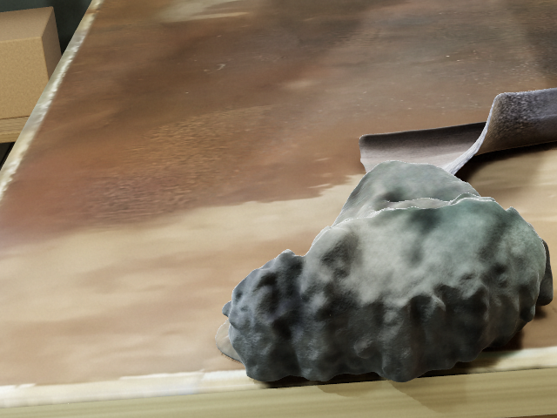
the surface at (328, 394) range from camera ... 0.614 m
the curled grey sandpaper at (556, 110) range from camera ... 0.807 m
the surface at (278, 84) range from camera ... 0.972 m
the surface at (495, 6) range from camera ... 1.086 m
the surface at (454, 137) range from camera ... 0.828 m
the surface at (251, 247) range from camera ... 0.737 m
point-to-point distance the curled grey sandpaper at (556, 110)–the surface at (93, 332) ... 0.290 m
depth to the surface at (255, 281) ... 0.583 m
